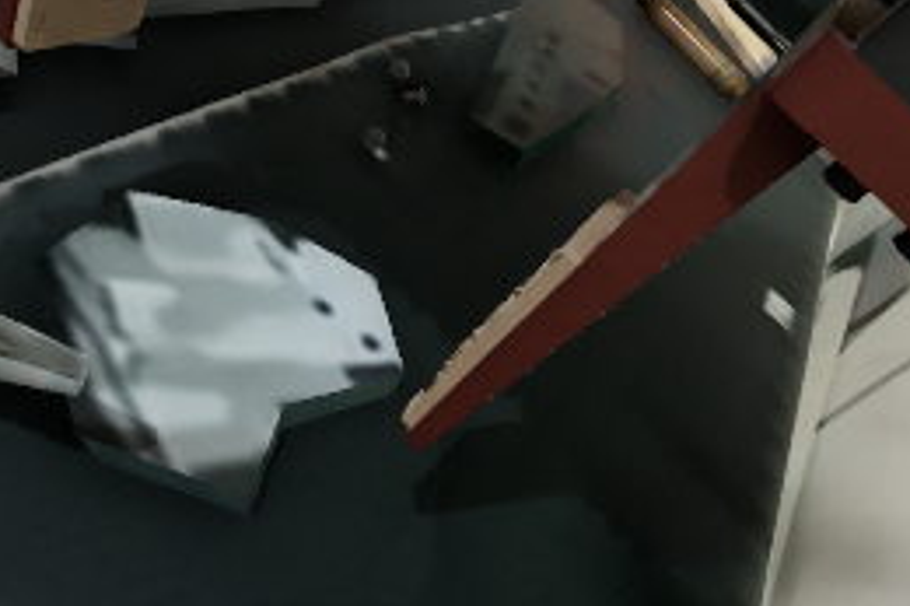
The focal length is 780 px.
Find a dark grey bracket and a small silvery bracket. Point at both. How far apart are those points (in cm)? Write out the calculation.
Dark grey bracket: pixel (561, 64), depth ≈ 28.2 cm
Small silvery bracket: pixel (176, 369), depth ≈ 13.0 cm
Gap in the image plane ≈ 13.7 cm
Depth gap = 28.2 - 13.0 = 15.2 cm
Distance = √(gap in the image plane² + depth gap²) = √(13.7² + 15.2²) = 20.5 cm
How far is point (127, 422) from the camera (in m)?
0.120
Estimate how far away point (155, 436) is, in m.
0.121
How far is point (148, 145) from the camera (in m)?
0.165
